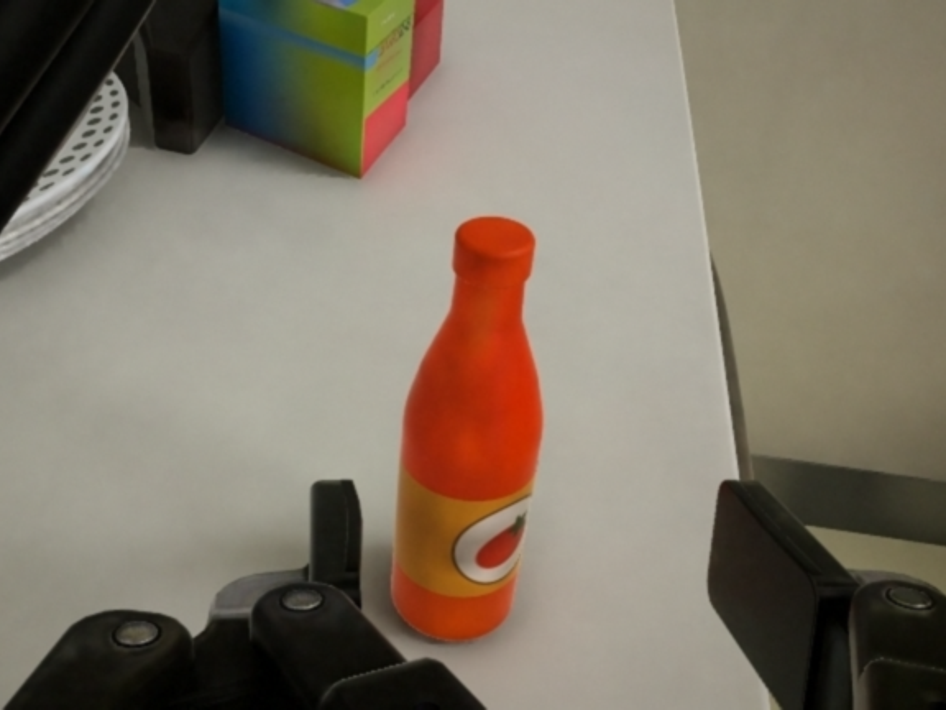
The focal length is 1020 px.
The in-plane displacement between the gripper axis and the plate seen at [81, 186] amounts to 0.13 meters left and 0.03 meters up.
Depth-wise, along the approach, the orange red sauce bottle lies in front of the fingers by 0.05 meters.
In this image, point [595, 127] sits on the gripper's right.
